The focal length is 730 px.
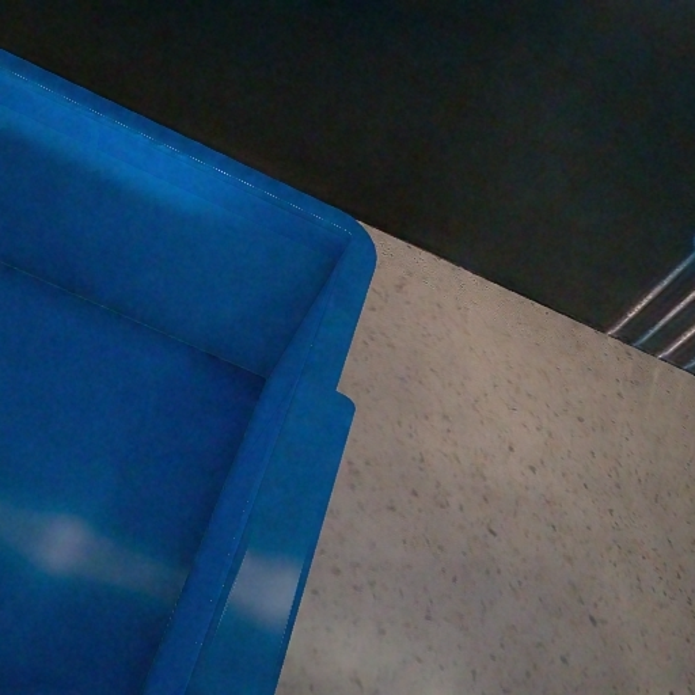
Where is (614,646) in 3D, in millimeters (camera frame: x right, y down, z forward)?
(118, 132, 322)

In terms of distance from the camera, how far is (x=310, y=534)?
19.0cm

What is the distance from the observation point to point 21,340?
11.53 inches

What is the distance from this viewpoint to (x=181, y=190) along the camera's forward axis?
262 millimetres

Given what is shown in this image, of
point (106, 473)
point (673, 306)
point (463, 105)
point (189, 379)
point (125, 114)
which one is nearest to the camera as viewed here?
point (125, 114)

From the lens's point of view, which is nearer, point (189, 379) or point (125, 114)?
point (125, 114)

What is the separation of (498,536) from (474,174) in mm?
186

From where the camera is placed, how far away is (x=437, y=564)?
0.313 m

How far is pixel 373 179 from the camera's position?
403 mm

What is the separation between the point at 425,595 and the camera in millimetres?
303

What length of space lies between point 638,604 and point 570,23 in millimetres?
266

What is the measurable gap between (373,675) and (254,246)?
16.8 cm

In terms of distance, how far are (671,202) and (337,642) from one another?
0.271 metres

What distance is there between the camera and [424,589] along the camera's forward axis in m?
0.304

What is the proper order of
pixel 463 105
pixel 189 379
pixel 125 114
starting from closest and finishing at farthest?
pixel 125 114
pixel 189 379
pixel 463 105

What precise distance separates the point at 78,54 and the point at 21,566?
267 millimetres

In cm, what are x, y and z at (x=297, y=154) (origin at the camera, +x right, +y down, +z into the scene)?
(-2.7, -10.6, 40.0)

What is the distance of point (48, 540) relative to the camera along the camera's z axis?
0.254 m

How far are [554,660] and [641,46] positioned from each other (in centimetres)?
26.9

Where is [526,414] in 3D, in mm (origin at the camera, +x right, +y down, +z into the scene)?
(93, 35, 383)

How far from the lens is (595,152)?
364 mm

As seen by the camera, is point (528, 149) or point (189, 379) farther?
point (528, 149)

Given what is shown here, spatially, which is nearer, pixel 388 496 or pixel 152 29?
pixel 388 496
